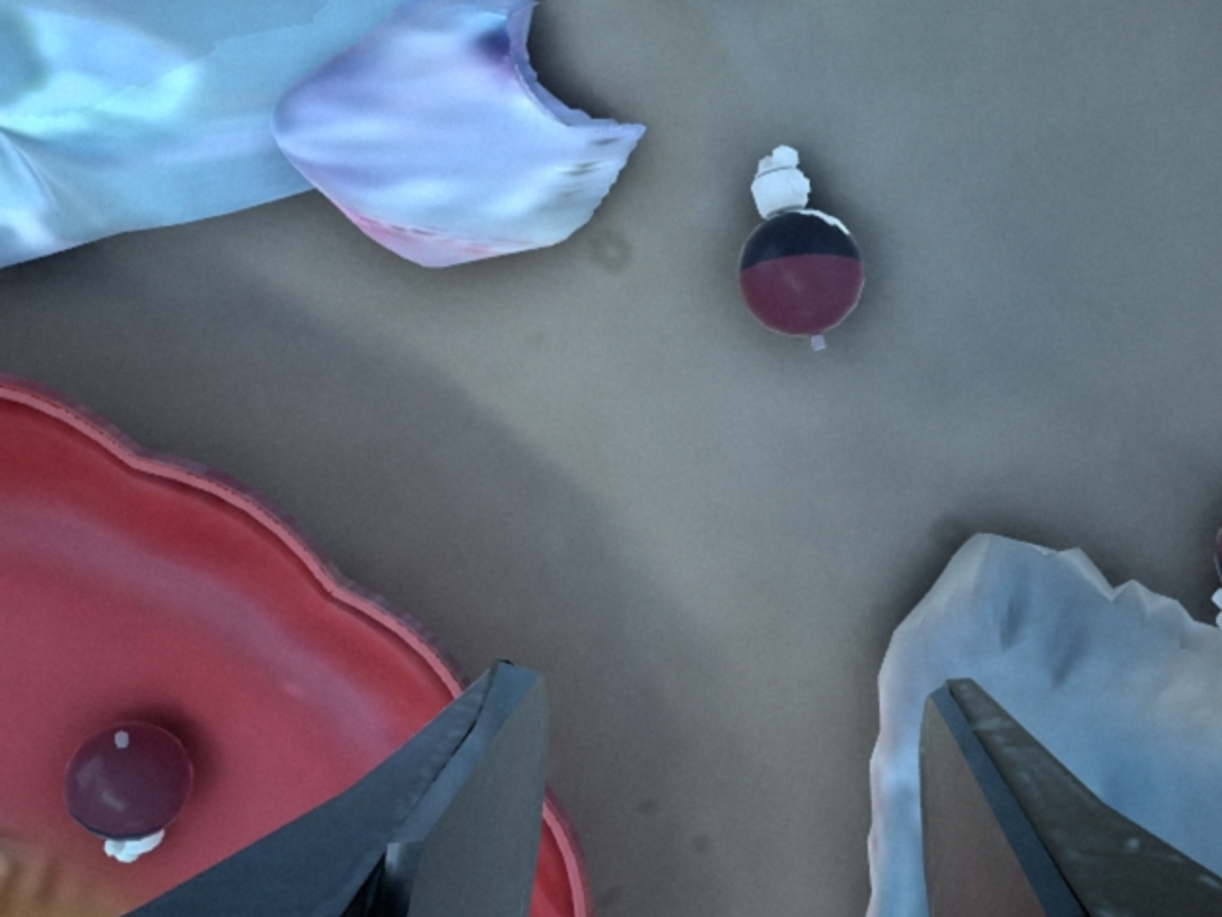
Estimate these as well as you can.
[INFO] width of the crumpled pale lavender scrap at <469, 106>: 1.7 inches.
[INFO] the crumpled pale lavender scrap at <469, 106> depth value: 8.5 inches.
[INFO] the figurine at <785, 261> distance to camera: 8.9 inches.
